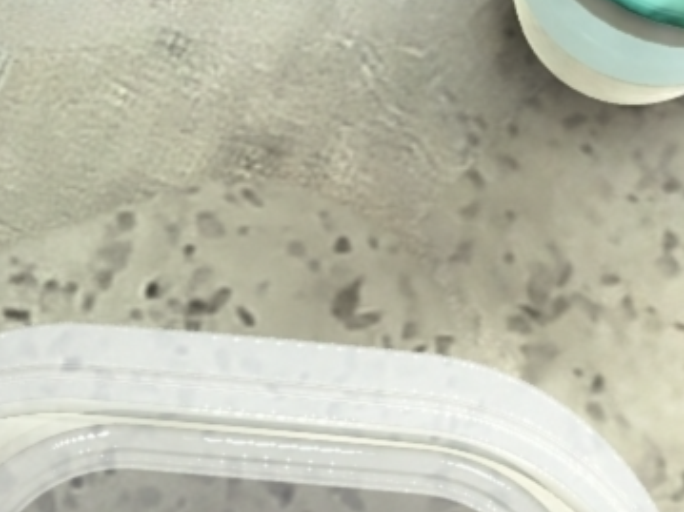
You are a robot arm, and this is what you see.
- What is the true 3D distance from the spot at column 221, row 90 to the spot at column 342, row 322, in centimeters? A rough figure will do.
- Somewhere around 4 cm.
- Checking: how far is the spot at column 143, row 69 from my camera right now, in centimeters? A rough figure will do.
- The depth is 35 cm.
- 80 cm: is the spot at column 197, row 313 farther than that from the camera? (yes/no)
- No.
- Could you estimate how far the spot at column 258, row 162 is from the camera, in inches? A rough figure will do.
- About 14 in from the camera.
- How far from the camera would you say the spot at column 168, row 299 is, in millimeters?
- The camera is 354 mm from the spot at column 168, row 299.
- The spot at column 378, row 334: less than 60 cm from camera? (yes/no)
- Yes.
